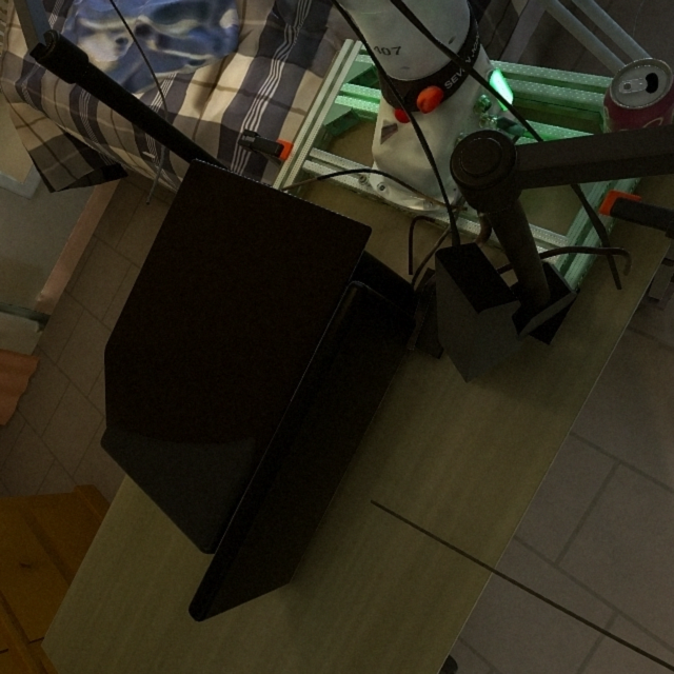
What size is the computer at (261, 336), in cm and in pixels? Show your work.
True span ≈ 43.9 cm
Edges: (173, 524), (322, 206)
Span in pixels = √((322 − 173)² + (524 − 206)²) = 351 px
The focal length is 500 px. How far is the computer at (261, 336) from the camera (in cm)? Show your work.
Distance = focal length × true span / span in pixels = 500 × 43.9 / 351 = 62.5 cm
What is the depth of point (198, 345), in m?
0.631
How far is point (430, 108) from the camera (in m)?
0.568
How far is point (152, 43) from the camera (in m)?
1.208
